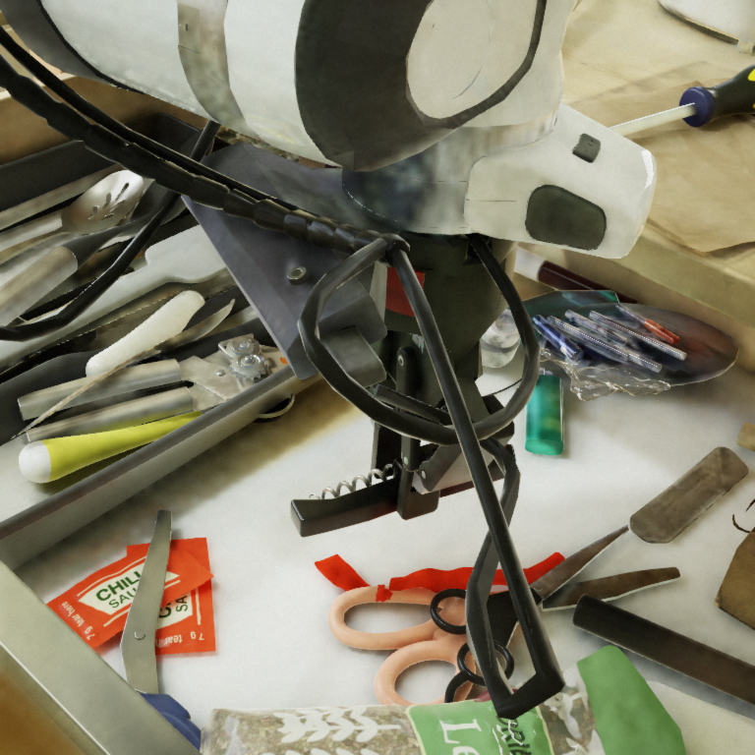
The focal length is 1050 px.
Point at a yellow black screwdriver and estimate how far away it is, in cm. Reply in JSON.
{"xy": [738, 91], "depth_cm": 60.0}
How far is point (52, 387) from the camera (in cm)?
63.9
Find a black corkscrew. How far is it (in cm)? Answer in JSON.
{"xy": [306, 524], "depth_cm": 52.9}
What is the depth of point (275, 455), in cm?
64.6
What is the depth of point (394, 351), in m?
0.505
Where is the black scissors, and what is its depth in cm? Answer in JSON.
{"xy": [571, 562], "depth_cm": 57.7}
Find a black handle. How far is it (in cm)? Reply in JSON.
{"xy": [725, 680], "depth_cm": 51.8}
